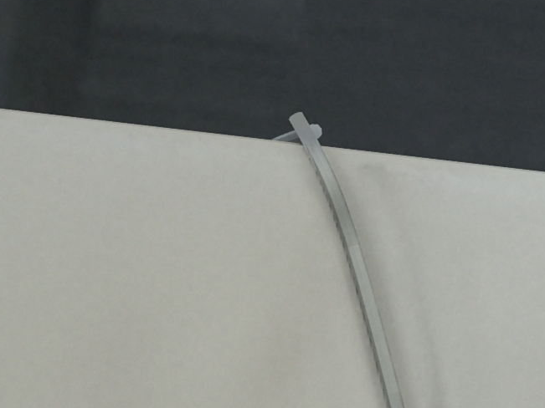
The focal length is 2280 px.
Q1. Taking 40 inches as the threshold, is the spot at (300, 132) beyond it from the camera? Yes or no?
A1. No

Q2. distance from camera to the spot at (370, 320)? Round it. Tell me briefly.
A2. Maybe 21 inches.

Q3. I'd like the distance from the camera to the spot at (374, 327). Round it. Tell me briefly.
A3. Approximately 21 inches.

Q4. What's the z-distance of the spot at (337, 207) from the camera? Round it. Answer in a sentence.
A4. It's 21 inches away.

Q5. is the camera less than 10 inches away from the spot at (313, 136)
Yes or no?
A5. No

